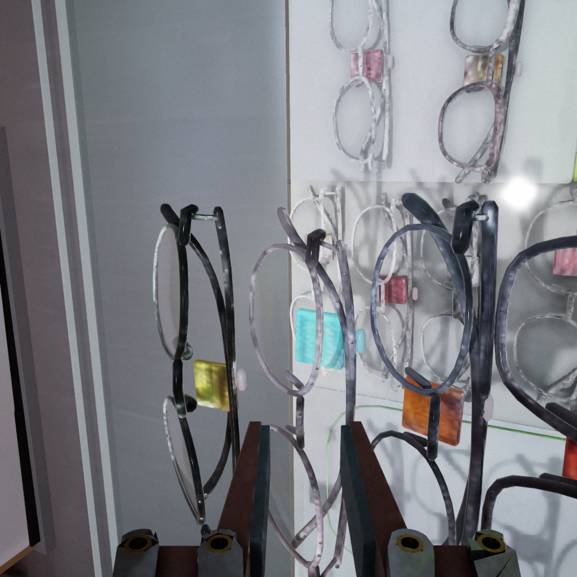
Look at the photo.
(1) so is the black frames at (x=218, y=374) left of the tool tip or what
A) No
B) Yes
Solution: B
(2) Please tell me the depth of the black frames at (x=218, y=374) as seen from the camera.
A) 23.1 cm
B) 14.8 cm
Solution: A
(3) Forward gap along the tool axis between gripper tips and point (x=341, y=333)?
A) 5.1 cm
B) 1.1 cm
C) 2.4 cm
Solution: C
(4) does the gripper's pointing line pass within 2 cm of point (x=341, y=333)
A) Yes
B) No
Solution: B
(5) What is the projected distance from the fingertips to point (x=343, y=347) along the approach direction?
A) 4.8 cm
B) 0.6 cm
C) 2.4 cm
D) 1.2 cm
Solution: C
